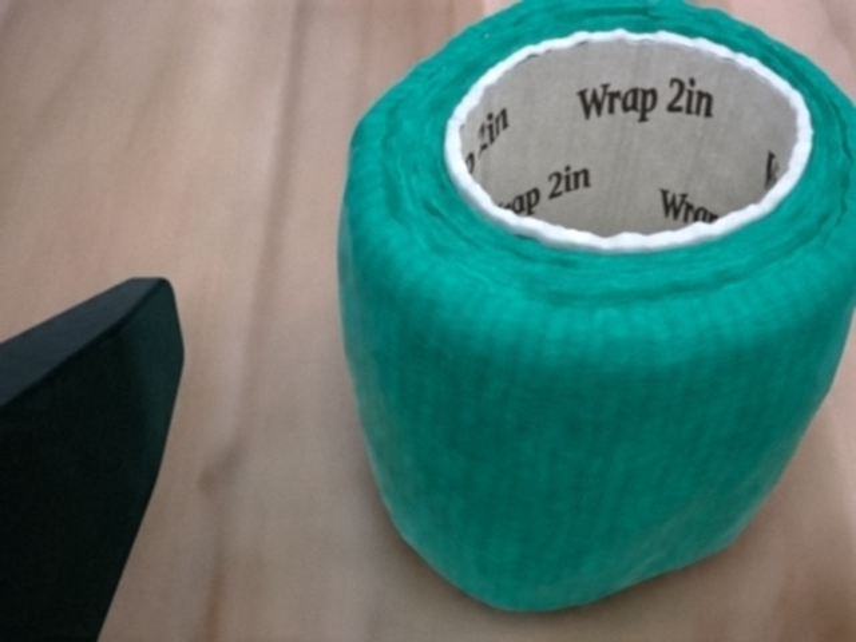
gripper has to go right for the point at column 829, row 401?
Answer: Yes
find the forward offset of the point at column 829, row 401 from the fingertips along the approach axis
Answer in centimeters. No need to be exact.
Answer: 2cm ahead.
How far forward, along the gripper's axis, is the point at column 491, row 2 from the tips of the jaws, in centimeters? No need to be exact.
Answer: 10cm along the approach axis.
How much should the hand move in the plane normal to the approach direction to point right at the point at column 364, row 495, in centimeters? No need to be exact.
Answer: Move 2cm left and 3cm down.
